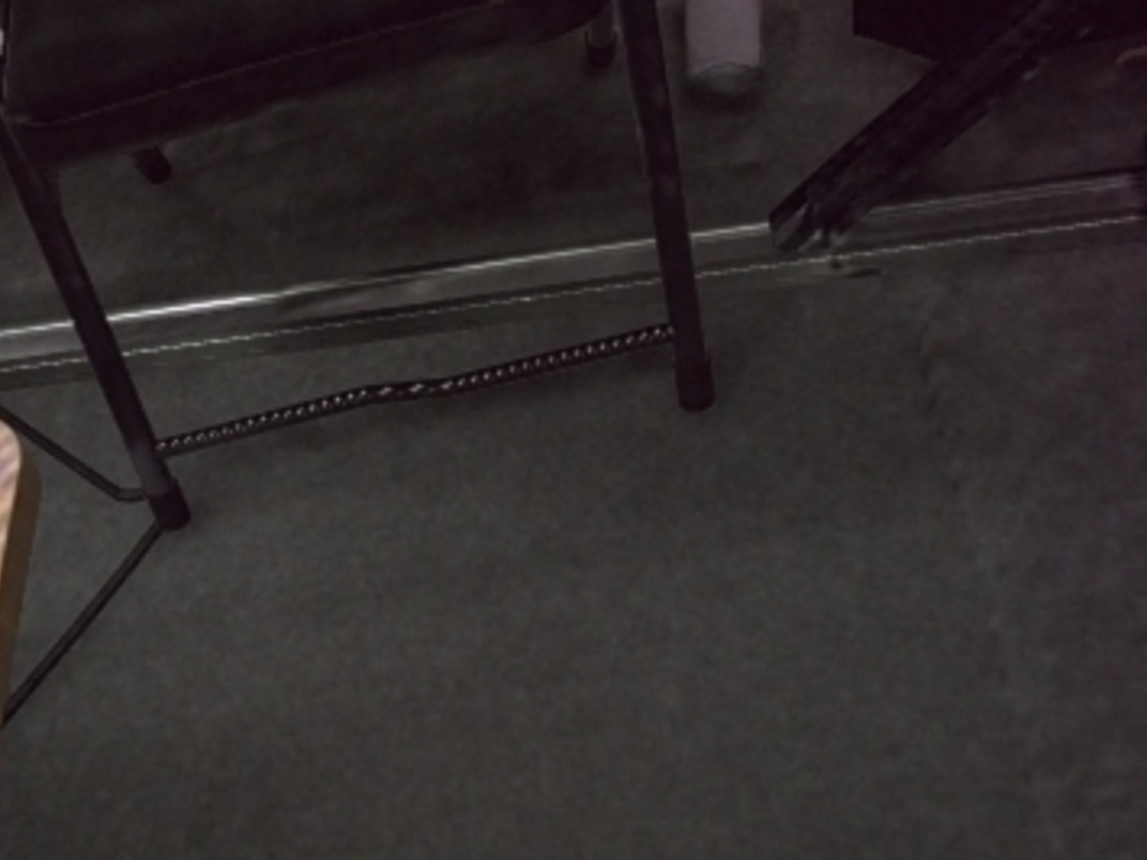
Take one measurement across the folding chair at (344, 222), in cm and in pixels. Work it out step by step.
Physical span ≈ 43.9 cm
Opposite edges: (49, 267), (681, 171)
Span in the image = sqrt((681 - 49)^2 + (267 - 171)^2) = 639 px
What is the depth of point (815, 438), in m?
1.201
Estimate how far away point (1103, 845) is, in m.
0.979
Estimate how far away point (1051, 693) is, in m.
1.043
